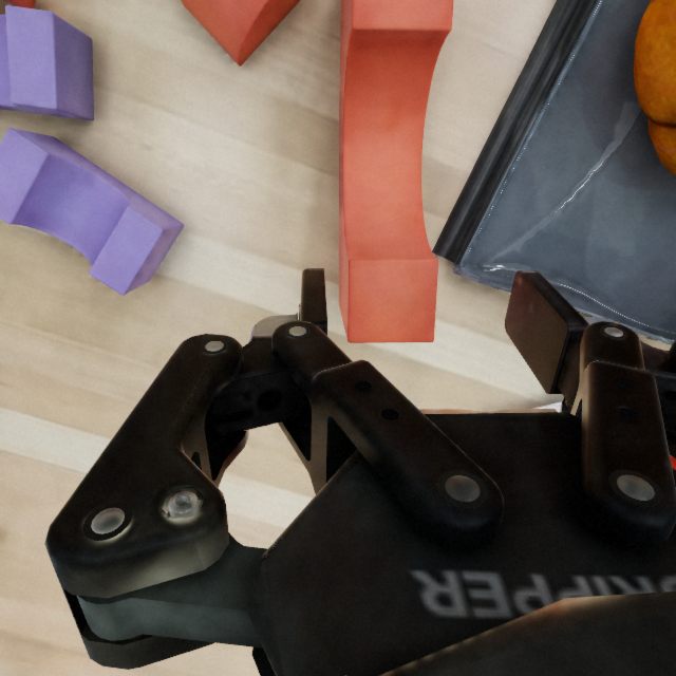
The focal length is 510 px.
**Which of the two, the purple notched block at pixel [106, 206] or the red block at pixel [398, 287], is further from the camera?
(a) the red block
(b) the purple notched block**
b

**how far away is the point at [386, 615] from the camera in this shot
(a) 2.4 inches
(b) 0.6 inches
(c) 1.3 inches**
a

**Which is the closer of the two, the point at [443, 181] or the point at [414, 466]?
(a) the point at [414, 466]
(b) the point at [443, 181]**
a

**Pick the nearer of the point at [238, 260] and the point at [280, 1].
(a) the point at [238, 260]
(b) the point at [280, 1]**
b

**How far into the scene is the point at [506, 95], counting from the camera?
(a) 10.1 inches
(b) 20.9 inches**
a

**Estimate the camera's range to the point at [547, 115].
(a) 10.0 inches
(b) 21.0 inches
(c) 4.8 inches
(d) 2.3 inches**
a

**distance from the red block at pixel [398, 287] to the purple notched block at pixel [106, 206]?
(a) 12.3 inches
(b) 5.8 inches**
b

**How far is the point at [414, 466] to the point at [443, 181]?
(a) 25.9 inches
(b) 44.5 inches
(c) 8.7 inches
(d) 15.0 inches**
c

